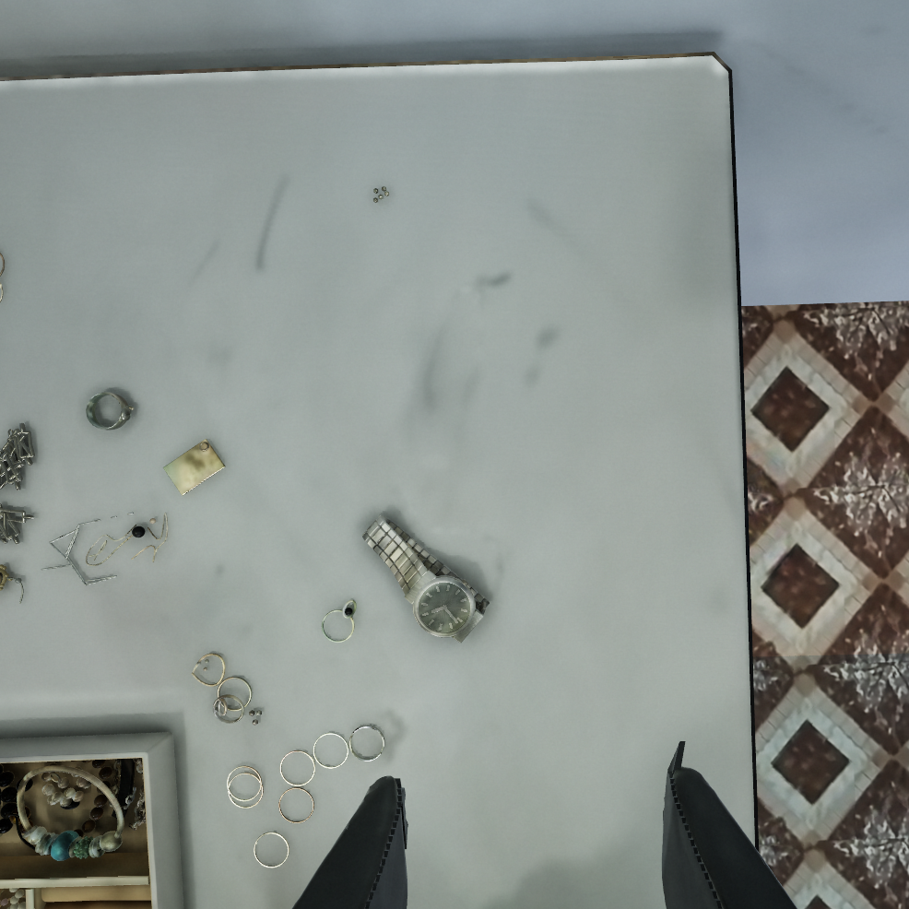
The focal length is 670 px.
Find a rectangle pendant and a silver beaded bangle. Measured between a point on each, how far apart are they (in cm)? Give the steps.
Rectangle pendant: pixel (184, 481), depth ≈ 37.0 cm
Silver beaded bangle: pixel (96, 845), depth ≈ 35.5 cm
Gap across the image ≈ 19.6 cm
Depth gap = 37.0 - 35.5 = 1.5 cm
Straight-line distance = √(gap across the image² + depth gap²) = √(19.6² + 1.5²) = 19.7 cm
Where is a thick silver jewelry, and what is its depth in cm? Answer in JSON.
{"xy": [19, 443], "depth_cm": 37.0}
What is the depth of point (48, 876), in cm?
35.2
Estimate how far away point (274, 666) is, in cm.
37.3
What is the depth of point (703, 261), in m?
0.367
